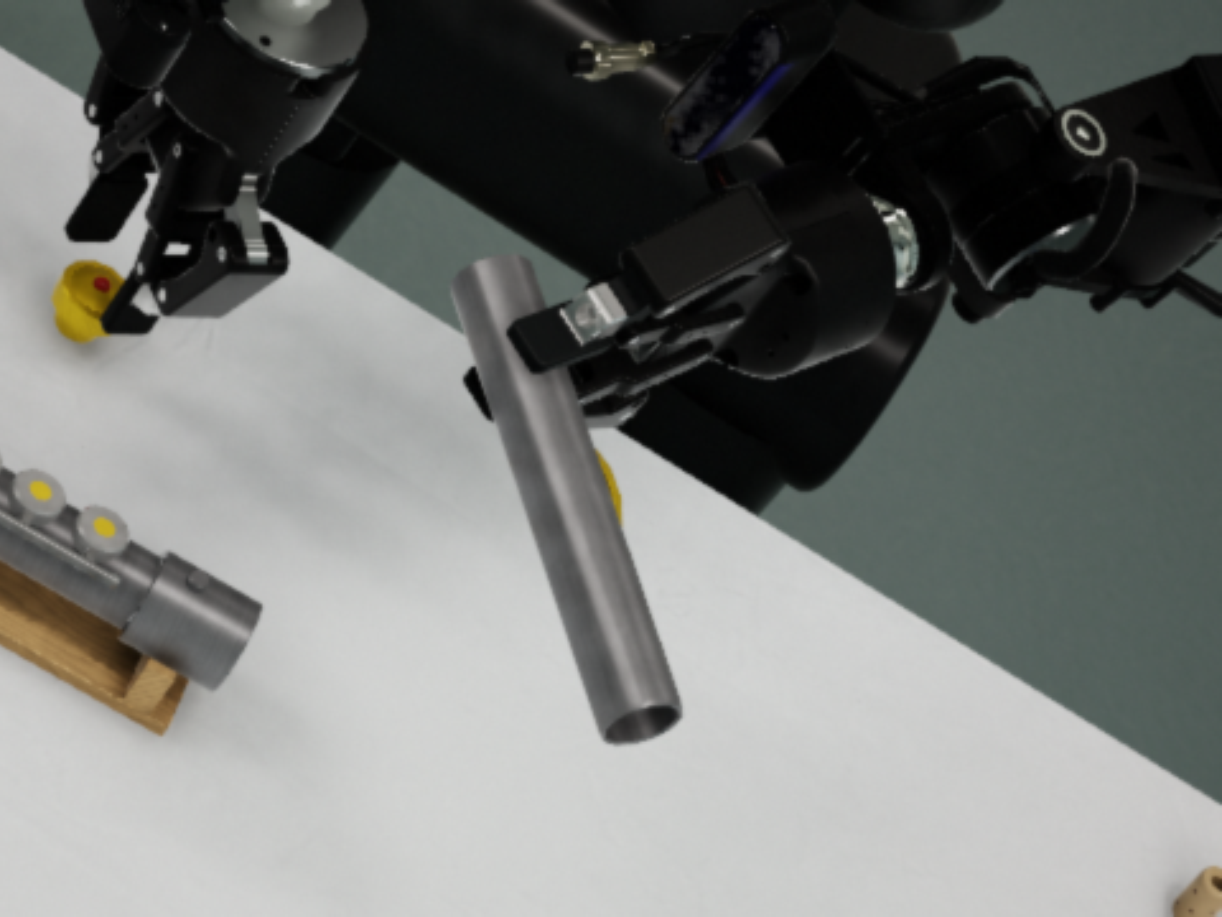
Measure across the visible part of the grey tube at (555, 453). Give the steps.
True size ≈ 19.1 cm
Endpoints: (489, 257), (651, 738)
Size in pixels = √((651 − 489)² + (738 − 257)²) = 508 px
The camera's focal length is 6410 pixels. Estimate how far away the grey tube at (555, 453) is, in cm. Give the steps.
Depth = focal length × true size / size in pixels = 6410 × 19.1 / 508 = 241.0 cm
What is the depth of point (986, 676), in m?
2.691
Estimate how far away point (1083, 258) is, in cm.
245.1
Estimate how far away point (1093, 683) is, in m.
3.926
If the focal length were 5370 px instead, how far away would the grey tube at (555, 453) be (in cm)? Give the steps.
Depth = focal length × true size / size in pixels = 5370 × 19.1 / 508 = 201.9 cm
